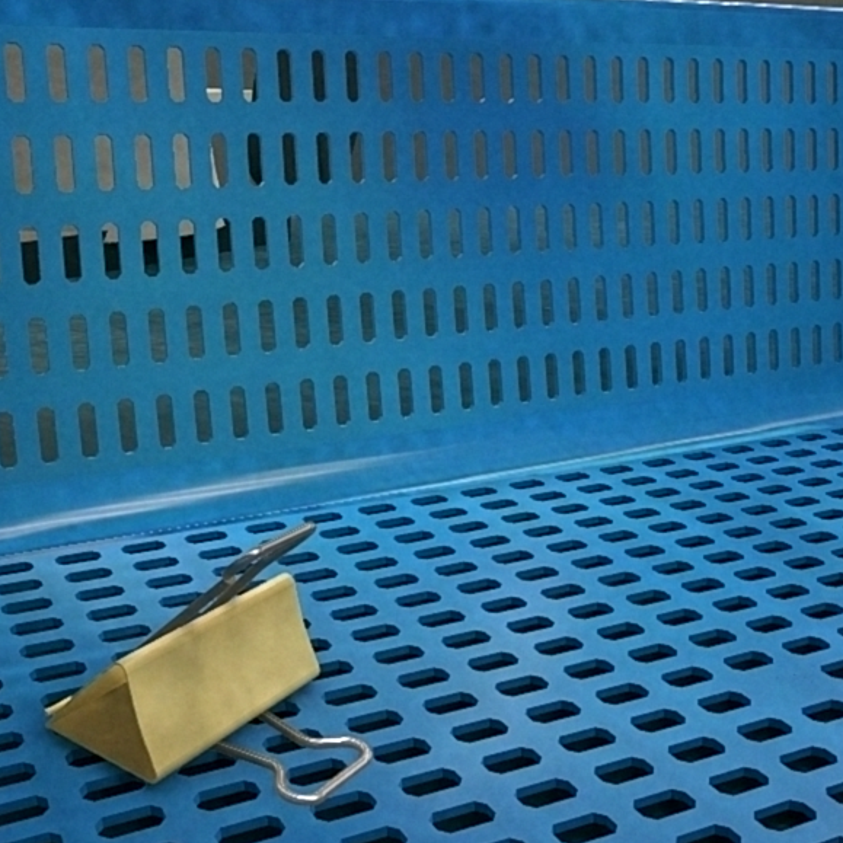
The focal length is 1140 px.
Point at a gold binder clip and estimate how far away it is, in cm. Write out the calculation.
Position in the image: (190, 712)
Edge pixels: (174, 617), (322, 802)
Apparent span = √((322 - 174)² + (802 - 617)²) = 237 px
Real span ≈ 2.9 cm
Distance = focal length × real span / apparent span = 1140 × 2.9 / 237 = 13.9 cm
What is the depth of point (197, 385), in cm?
22.3
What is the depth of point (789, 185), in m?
0.284
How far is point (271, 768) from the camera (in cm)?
14.1
